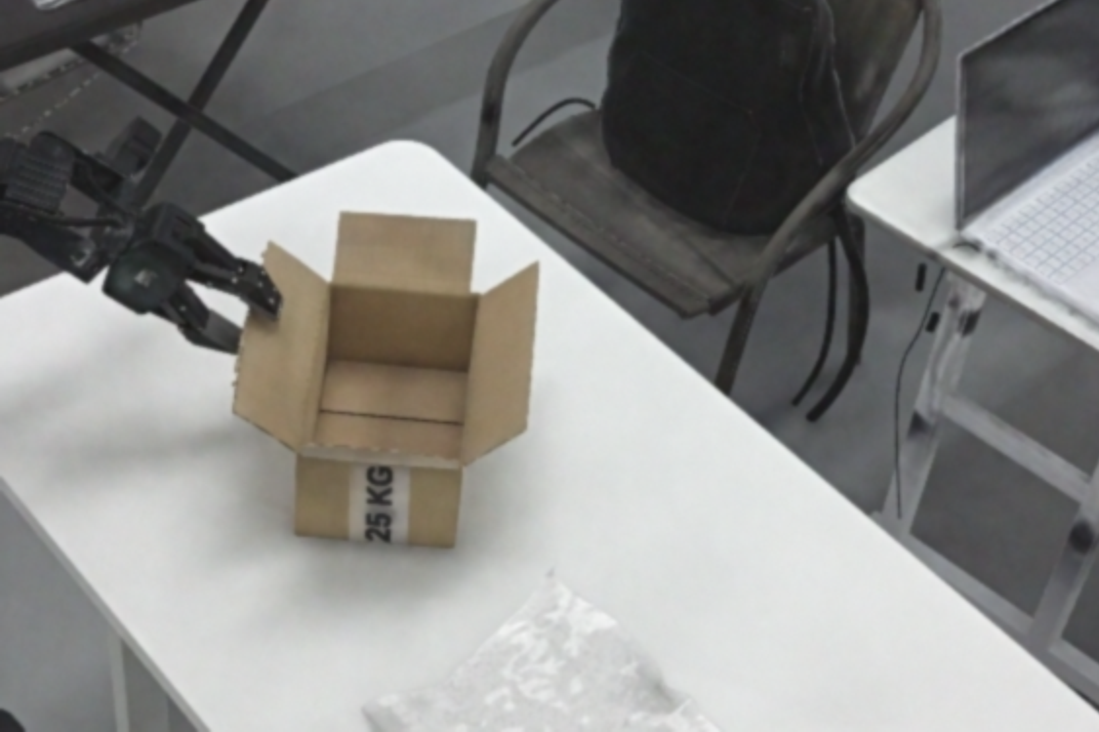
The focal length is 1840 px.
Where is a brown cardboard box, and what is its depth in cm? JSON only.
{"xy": [379, 334], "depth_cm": 170.8}
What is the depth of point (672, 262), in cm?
248.3
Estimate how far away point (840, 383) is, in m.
2.80
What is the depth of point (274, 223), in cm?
187.1
